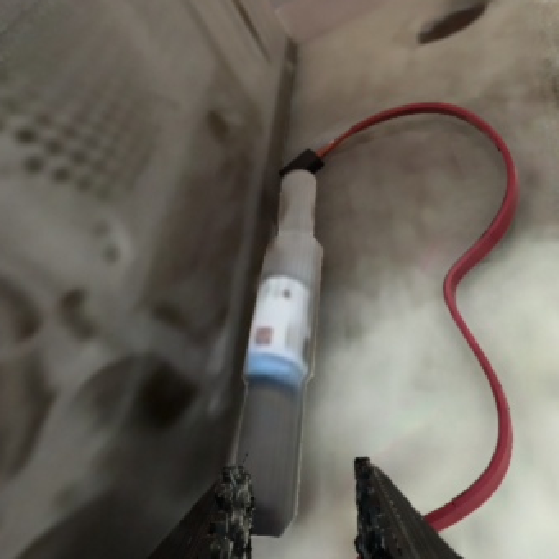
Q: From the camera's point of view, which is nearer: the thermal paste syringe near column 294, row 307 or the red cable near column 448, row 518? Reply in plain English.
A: It's the red cable.
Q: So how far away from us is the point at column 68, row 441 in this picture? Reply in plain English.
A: It's roughly 0.103 m from the lens.
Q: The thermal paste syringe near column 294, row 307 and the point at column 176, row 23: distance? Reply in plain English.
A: Straight line: 0.138 m.
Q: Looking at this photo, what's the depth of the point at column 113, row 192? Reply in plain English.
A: That's 0.140 m.
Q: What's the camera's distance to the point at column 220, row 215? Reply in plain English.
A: It's about 0.189 m away.
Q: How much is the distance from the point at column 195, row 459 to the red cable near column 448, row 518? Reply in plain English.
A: Best guess: 0.074 m.
